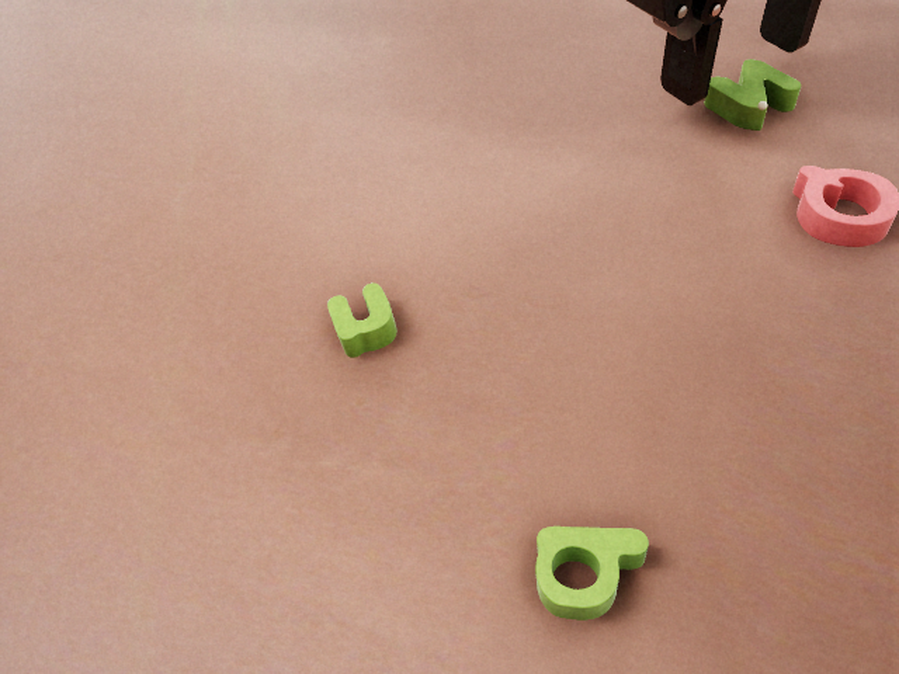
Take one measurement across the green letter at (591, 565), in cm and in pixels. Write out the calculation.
Actual size ~ 2.4 cm
Opposite edges: (590, 618), (592, 528)
Apparent size = sqrt((592 - 590)**2 + (618 - 528)**2) = 90 px
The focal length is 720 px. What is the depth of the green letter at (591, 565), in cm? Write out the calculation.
Depth = focal length * actual size / apparent size = 720 * 2.4 / 90 = 19.2 cm
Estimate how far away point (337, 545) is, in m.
0.224
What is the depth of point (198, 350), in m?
0.281
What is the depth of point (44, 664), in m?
0.213
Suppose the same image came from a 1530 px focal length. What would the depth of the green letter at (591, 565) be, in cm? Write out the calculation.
Depth = focal length * actual size / apparent size = 1530 * 2.4 / 90 = 40.8 cm
